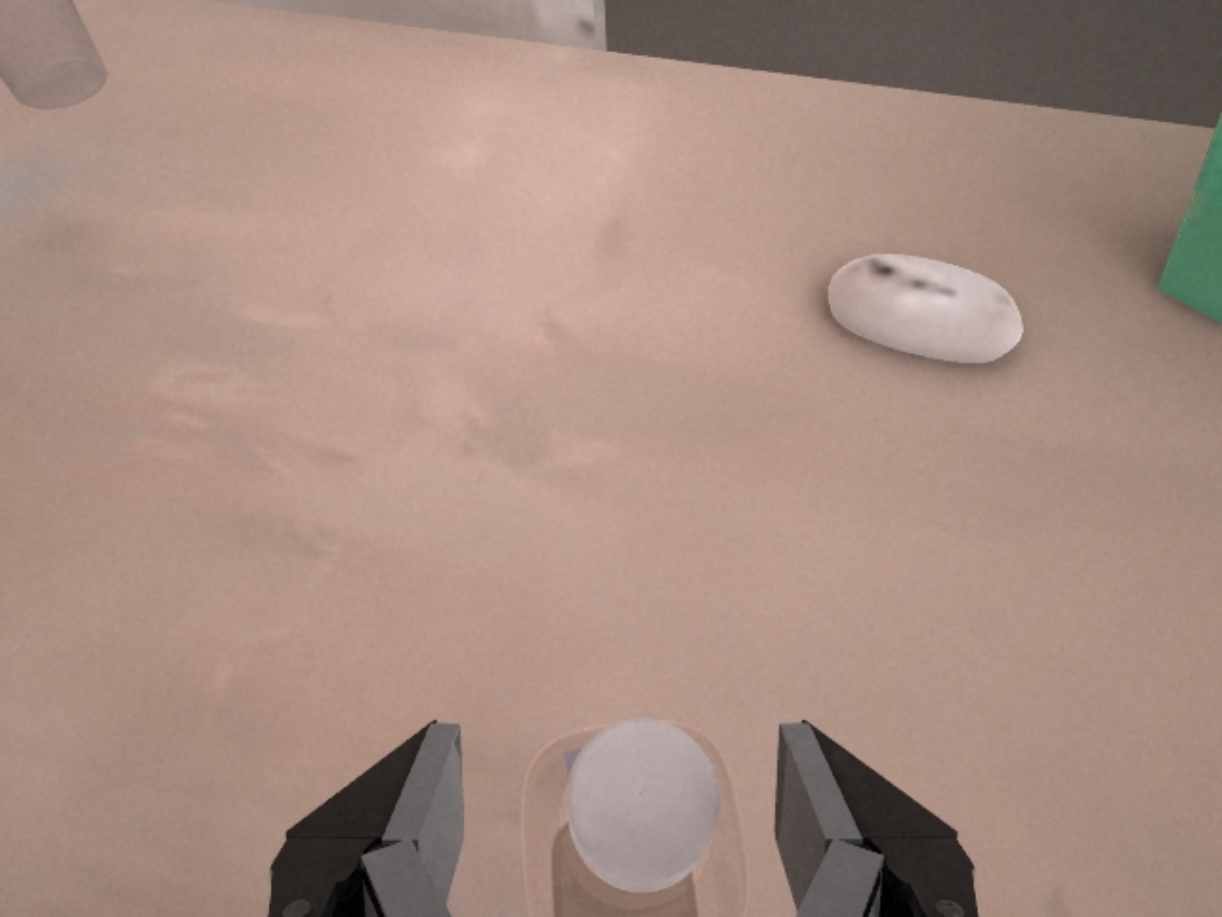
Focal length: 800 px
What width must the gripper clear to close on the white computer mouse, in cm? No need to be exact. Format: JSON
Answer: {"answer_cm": 6}
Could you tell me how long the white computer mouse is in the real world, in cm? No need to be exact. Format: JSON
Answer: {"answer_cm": 12}
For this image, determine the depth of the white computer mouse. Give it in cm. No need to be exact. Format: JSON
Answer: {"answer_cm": 49}
